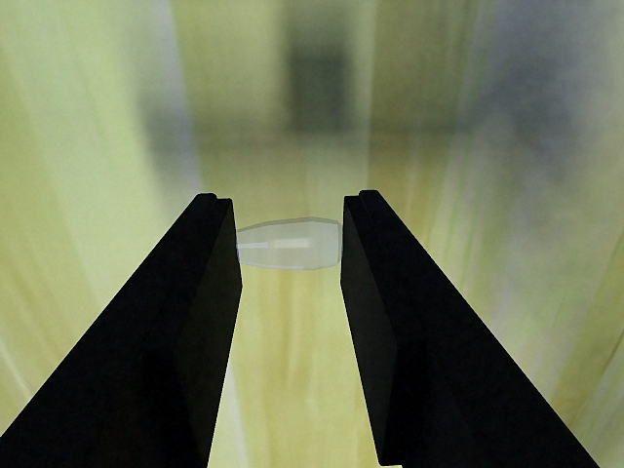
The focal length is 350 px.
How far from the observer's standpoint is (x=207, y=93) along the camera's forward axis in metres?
0.150

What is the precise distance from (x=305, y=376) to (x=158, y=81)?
188 mm

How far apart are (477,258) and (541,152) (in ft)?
0.201

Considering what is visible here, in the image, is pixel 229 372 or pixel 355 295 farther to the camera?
pixel 229 372

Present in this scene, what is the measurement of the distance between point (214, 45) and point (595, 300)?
24.8 centimetres

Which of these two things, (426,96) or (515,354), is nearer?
(426,96)

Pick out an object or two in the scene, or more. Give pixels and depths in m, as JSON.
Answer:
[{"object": "clear false nail", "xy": [285, 241], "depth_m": 0.072}]

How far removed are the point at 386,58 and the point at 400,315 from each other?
137 mm

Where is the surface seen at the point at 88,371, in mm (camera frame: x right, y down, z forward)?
(-20, 12, 31)

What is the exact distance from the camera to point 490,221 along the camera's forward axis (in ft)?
0.598

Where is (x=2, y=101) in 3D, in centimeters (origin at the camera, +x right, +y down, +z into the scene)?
(-13.2, -5.6, 14.8)

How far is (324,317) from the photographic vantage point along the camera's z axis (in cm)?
20.7

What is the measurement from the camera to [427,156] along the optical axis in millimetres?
166

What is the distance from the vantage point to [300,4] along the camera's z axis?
137 mm

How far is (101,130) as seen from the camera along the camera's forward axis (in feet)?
0.509

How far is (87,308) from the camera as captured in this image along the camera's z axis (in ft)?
0.650

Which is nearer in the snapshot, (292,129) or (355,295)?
(355,295)

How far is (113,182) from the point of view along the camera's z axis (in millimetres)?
166
